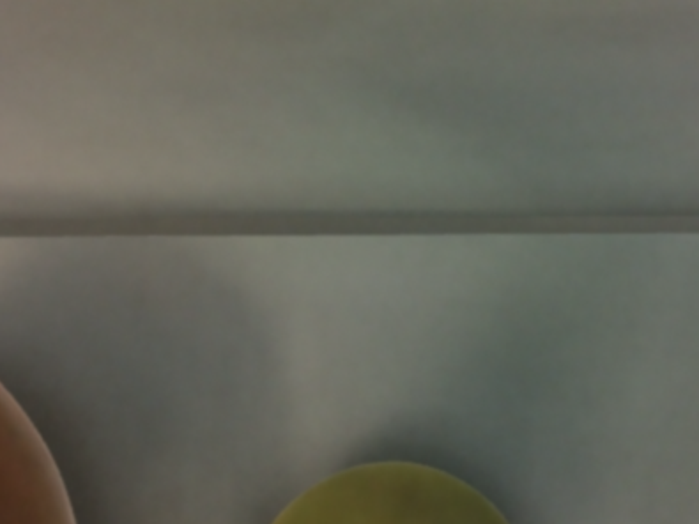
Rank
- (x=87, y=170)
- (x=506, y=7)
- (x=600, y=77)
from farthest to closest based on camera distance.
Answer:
1. (x=87, y=170)
2. (x=600, y=77)
3. (x=506, y=7)

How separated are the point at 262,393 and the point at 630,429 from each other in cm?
7.7

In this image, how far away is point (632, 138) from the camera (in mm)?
140

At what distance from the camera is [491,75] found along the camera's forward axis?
112mm

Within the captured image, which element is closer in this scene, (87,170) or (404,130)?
(404,130)

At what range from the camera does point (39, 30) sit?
0.324 feet

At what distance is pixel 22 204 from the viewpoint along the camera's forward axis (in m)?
0.192

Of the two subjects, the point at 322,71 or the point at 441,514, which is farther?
the point at 441,514

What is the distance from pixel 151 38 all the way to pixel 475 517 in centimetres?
9.6

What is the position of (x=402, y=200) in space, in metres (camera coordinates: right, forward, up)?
(0.011, 0.188, 0.013)

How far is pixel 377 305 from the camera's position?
0.605ft

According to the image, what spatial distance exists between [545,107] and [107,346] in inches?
4.19

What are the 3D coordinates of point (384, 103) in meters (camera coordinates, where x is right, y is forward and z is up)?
(0.005, 0.123, 0.022)

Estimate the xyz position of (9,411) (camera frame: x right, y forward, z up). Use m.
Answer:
(-0.057, 0.151, -0.025)

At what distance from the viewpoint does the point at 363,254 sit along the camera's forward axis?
18.6cm

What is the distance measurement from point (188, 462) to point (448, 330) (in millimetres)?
60

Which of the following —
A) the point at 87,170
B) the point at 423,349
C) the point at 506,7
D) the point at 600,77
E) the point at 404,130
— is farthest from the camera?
the point at 423,349

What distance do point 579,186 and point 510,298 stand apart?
2.8 cm

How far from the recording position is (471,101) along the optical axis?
0.122m

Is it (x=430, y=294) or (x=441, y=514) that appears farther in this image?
(x=430, y=294)

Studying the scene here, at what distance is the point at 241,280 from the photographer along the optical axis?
0.610 ft

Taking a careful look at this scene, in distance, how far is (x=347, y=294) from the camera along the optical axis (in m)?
0.185
